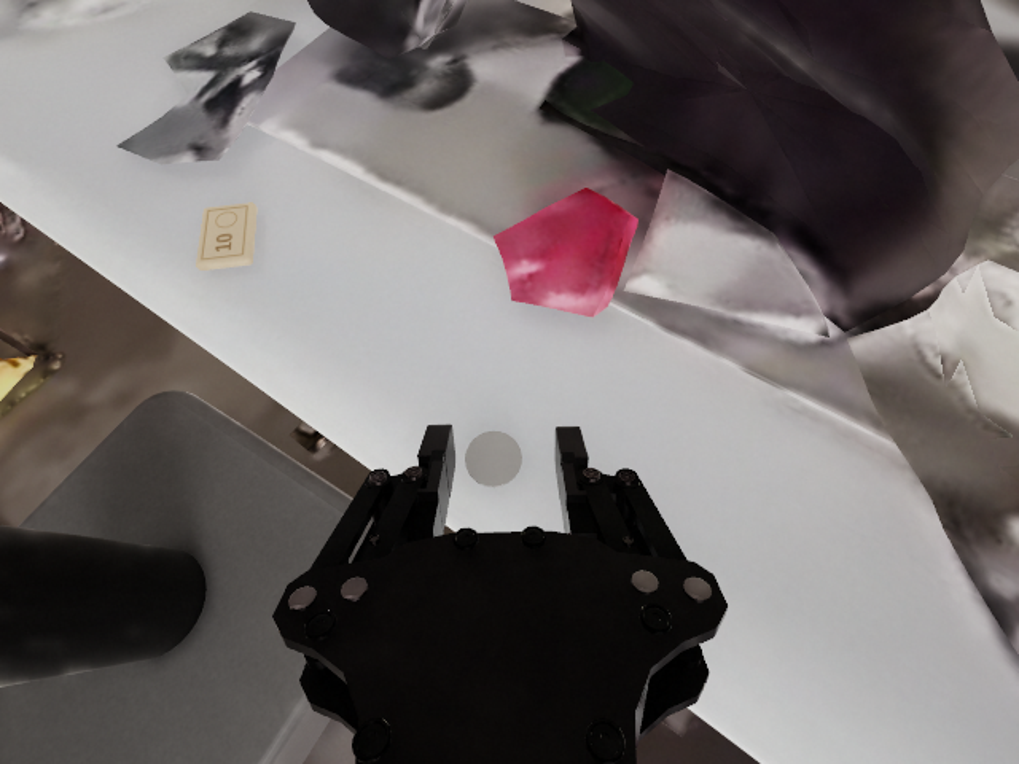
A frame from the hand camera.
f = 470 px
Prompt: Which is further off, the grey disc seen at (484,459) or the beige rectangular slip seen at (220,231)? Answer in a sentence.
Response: Comparing the grey disc seen at (484,459) with the beige rectangular slip seen at (220,231), the object at greater depth is the beige rectangular slip.

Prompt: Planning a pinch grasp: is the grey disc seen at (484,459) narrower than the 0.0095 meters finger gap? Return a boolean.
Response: false

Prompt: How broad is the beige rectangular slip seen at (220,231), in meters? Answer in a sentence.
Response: Measured across, the beige rectangular slip seen at (220,231) comes to 0.026 meters.

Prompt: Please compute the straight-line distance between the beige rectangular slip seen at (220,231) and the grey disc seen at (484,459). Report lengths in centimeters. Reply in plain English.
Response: Straight-line distance, the beige rectangular slip seen at (220,231) to the grey disc seen at (484,459): 17.5 centimeters.

